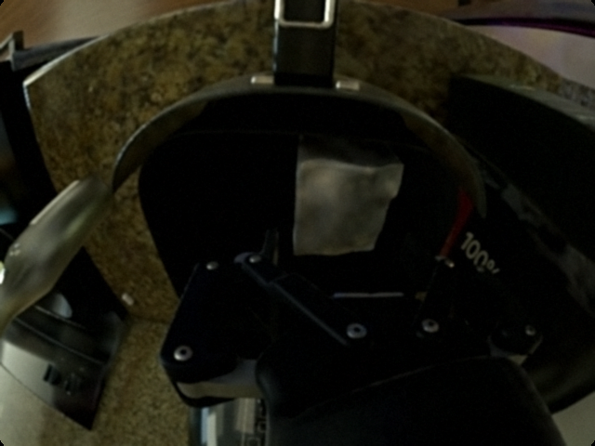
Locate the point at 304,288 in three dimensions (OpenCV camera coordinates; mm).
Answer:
(2, 23, 87)

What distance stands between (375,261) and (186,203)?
8.61 inches

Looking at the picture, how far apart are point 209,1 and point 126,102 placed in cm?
95.7

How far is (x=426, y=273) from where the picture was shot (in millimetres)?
123

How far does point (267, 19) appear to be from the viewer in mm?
184

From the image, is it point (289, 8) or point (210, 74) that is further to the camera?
point (210, 74)

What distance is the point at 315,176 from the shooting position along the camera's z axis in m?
0.150

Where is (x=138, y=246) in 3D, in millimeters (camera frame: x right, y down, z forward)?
(-270, 40, 374)

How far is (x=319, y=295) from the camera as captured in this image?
83 mm

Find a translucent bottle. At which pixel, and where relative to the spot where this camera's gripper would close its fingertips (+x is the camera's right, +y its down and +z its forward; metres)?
(20,279), offset (-0.326, 0.052, -0.018)

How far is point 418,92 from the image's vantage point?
0.725 feet

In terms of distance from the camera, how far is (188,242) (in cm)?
22.8

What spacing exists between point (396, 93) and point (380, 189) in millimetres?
135

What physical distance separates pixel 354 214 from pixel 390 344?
10.8 cm

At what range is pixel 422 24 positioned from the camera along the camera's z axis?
0.175 m

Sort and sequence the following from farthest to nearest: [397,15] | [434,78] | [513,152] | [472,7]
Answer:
[472,7], [434,78], [397,15], [513,152]

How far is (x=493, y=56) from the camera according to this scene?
0.179 metres

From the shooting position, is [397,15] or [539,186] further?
[397,15]
